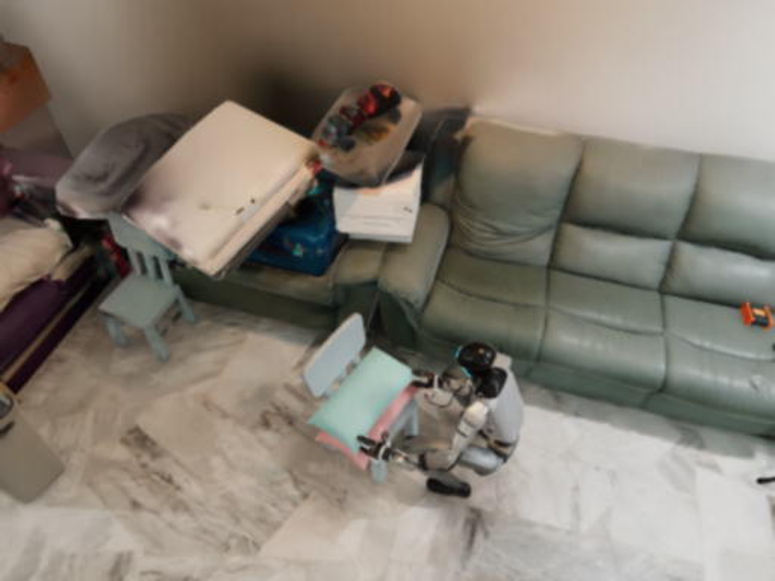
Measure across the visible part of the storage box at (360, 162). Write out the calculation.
Real size ≈ 47.8 cm
Opposite edges: (321, 159), (422, 168)
Size in the image = √((422 − 321)² + (168 − 159)²) = 101 px
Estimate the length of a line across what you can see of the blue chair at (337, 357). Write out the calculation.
Real size ≈ 35.9 cm
Opposite edges: (308, 390), (363, 329)
Size in the image = √((363 − 308)² + (390 − 329)²) = 82 px
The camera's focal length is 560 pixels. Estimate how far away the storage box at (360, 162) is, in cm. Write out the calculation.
Distance from the camera = focal length × real size / size in the image = 560 × 47.8 / 101 = 265.0 cm
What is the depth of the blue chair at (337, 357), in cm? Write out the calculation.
Distance from the camera = focal length × real size / size in the image = 560 × 35.9 / 82 = 245.2 cm
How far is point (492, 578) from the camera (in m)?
2.276
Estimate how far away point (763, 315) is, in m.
2.595
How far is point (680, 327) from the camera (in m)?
2.585
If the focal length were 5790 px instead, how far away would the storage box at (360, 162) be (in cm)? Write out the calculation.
Distance from the camera = focal length × real size / size in the image = 5790 × 47.8 / 101 = 2740.2 cm
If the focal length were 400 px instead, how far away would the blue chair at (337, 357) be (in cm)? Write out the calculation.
Distance from the camera = focal length × real size / size in the image = 400 × 35.9 / 82 = 175.1 cm
